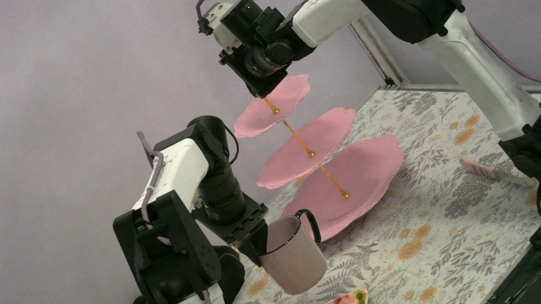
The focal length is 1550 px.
Determine whether point x=500, y=174 is located at a distance greater than 1 m from the camera. (yes/no)
Answer:
yes
Is point x=424, y=12 nearer the camera than point x=446, y=197 is? (yes/no)
Answer:
yes
By how much does the camera's distance to point x=361, y=69 exceed its distance to point x=253, y=67? Use m. Answer in a sentence.
Answer:
The depth of point x=361, y=69 exceeds that of point x=253, y=67 by 0.56 m.
Which is further into the scene, point x=35, y=292 or point x=317, y=7? Answer in a sentence.
Answer:
From the camera's viewpoint, the farther of point x=35, y=292 and point x=317, y=7 is point x=35, y=292.
What's the camera's distance to the mauve mug located at x=298, y=269? Use m. Answer in a sentence.
Answer:
The mauve mug located at x=298, y=269 lies at roughly 2.30 m from the camera.
Tell me how far it is between the mauve mug located at x=298, y=269 and point x=424, y=12. Use m. Answer in a sentence.
Answer:
The Euclidean distance from the mauve mug located at x=298, y=269 to point x=424, y=12 measures 0.46 m.
If I drew a straight line from point x=361, y=69 to point x=253, y=67, how long would it be? Use m. Answer in a sentence.
Answer:
The Euclidean distance from point x=361, y=69 to point x=253, y=67 measures 0.60 m.
